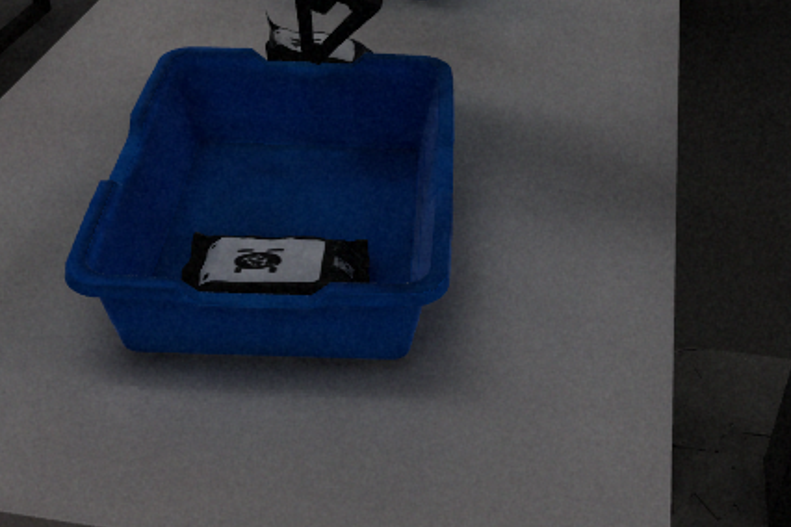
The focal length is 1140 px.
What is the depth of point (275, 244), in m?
0.806
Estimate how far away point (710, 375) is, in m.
1.501
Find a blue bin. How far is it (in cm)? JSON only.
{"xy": [231, 119], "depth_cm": 95.2}
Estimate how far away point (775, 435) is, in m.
1.334
